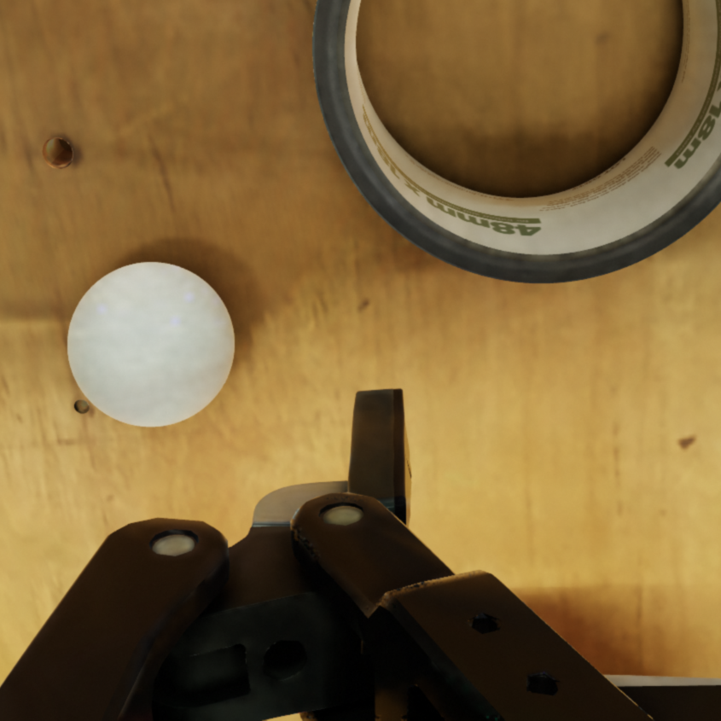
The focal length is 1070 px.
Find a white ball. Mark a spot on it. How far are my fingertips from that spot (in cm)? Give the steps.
Where the fingertips would meet: pixel (588, 427), depth ≈ 16.9 cm
White ball: pixel (132, 326), depth ≈ 23.9 cm
Ahead = object depth - fingertip depth = 23.9 - 16.9 = 7.0 cm
Right of the fingertips ≈ -8.6 cm
Down from the fingertips ≈ -1.5 cm
Distance = √(ahead² + right² + down²) = √(7.0² + (-8.6)² + (-1.5)²) = 11.2 cm
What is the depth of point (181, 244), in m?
0.271
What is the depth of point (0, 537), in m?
0.304
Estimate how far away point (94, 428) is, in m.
0.290
